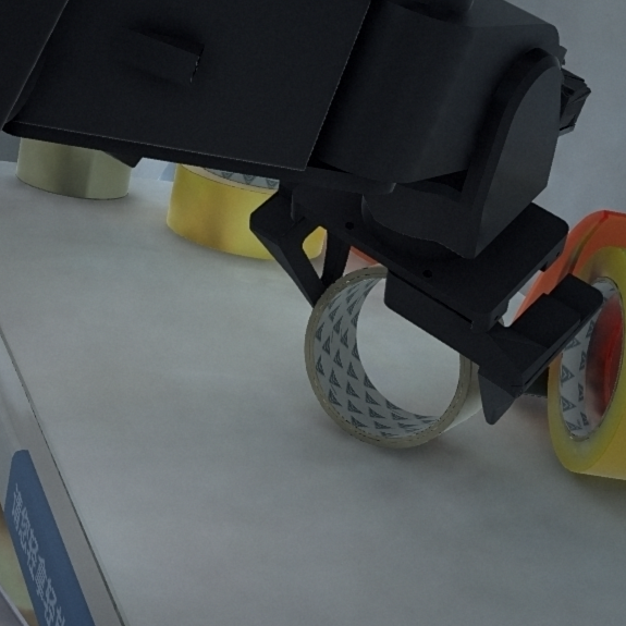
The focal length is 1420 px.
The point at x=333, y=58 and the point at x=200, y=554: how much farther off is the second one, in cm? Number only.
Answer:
9.3
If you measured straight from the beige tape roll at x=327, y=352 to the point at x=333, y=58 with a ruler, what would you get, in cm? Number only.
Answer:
27.2
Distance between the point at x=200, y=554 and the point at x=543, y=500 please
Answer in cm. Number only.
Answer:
19.3
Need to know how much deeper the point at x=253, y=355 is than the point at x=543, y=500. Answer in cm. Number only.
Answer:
10.7
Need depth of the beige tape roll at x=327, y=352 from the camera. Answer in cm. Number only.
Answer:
69.6
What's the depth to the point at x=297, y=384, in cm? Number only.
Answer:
73.5
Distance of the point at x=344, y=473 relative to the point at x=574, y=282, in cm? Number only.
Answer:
13.2
